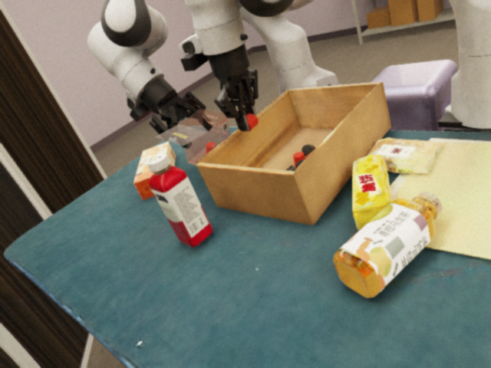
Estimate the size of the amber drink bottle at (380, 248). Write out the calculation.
Actual size ≈ 17.4 cm
Opposite edges: (345, 284), (429, 200)
Size in pixels = √((429 - 345)² + (284 - 200)²) = 119 px
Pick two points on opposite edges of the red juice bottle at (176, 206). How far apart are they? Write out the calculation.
Actual size ≈ 7.3 cm
Opposite edges: (164, 213), (197, 197)
Size in pixels = √((197 - 164)² + (213 - 197)²) = 37 px
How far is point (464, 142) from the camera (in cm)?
73.0
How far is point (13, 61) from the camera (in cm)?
169.5
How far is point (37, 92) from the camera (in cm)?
179.0
